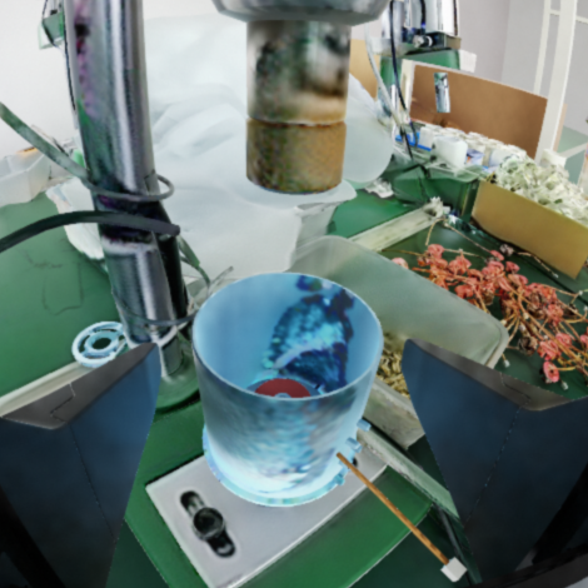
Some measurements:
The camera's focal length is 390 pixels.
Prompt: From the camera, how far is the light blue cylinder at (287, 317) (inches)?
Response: 5.2

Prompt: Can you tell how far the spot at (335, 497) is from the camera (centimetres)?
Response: 15.8

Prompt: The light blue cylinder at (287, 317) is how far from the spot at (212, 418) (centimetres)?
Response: 4.5

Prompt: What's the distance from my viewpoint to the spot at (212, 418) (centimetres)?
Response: 10.0

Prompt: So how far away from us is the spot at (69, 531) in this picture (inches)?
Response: 2.0

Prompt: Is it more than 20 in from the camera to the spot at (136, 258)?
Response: no

